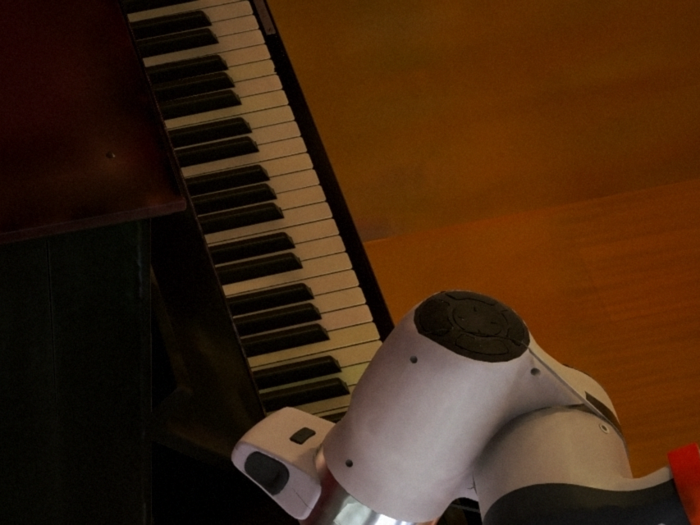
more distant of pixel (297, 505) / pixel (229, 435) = pixel (229, 435)
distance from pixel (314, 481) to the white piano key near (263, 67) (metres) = 1.28
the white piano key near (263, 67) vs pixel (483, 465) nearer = pixel (483, 465)
